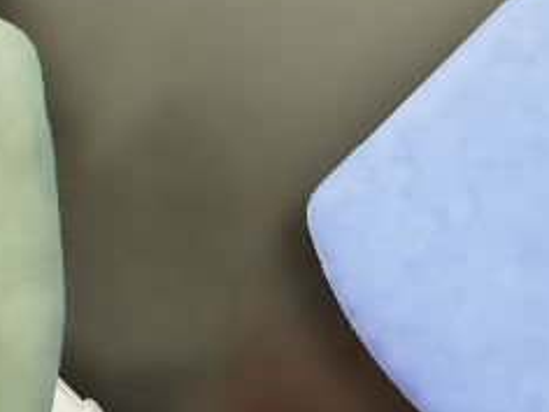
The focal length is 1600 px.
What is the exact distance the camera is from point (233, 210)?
21.1 cm

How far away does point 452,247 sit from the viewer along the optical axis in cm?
19.1

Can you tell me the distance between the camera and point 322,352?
213mm

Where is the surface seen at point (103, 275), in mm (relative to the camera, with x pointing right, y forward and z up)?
(-22, 214, -9)

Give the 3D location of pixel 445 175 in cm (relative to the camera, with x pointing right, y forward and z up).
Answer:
(2.0, 19.0, 0.4)

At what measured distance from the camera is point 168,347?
0.704 feet

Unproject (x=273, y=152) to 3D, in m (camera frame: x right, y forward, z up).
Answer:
(0.000, 0.209, 0.007)

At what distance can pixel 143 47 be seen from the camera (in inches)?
8.21

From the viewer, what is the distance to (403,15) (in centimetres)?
20.6

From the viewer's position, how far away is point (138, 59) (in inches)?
8.23

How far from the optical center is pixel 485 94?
18.7cm

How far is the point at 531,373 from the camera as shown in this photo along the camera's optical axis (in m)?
0.194
